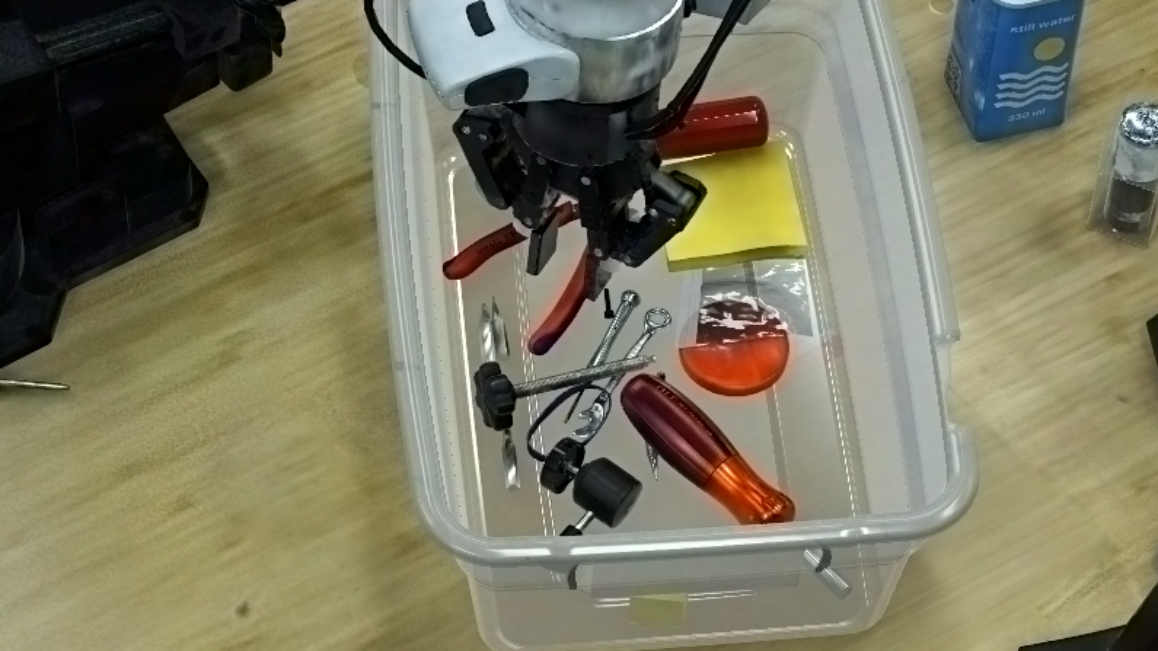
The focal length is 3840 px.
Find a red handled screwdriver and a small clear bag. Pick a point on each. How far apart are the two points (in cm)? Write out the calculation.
Red handled screwdriver: pixel (689, 439), depth ≈ 196.7 cm
Small clear bag: pixel (720, 296), depth ≈ 205.1 cm
Gap in the image plane ≈ 7.5 cm
Depth gap = 205.1 - 196.7 = 8.4 cm
Distance = √(gap in the image plane² + depth gap²) = √(7.5² + 8.4²) = 11.3 cm
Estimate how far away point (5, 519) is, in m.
1.954
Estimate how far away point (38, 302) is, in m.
2.028
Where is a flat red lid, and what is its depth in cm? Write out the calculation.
Location: (763, 356)
Edges: (687, 374), (786, 362)
Apparent size = √((786 - 687)² + (374 - 362)²) = 100 px
Physical size ≈ 5.3 cm
Distance = focal length · physical size / apparent size = 3840 · 5.3 / 100 = 203.5 cm
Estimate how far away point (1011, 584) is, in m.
1.967
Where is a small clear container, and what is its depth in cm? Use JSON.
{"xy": [1133, 165], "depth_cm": 205.8}
